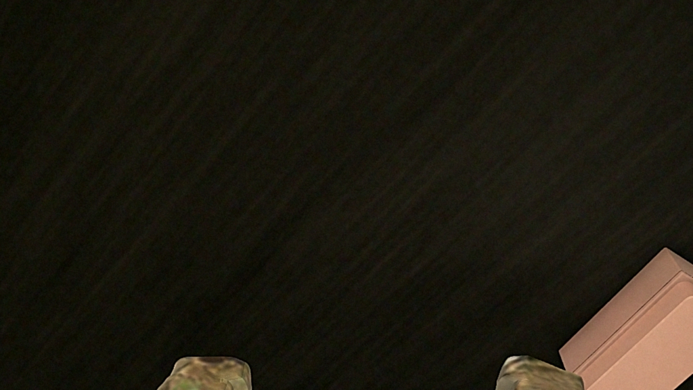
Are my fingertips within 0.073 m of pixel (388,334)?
yes
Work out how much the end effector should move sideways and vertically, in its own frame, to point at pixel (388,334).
0.011 m to the right / 0.029 m down
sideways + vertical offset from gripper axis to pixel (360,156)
0.003 m to the right / 0.020 m up
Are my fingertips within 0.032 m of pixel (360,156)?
no
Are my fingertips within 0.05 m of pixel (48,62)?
no
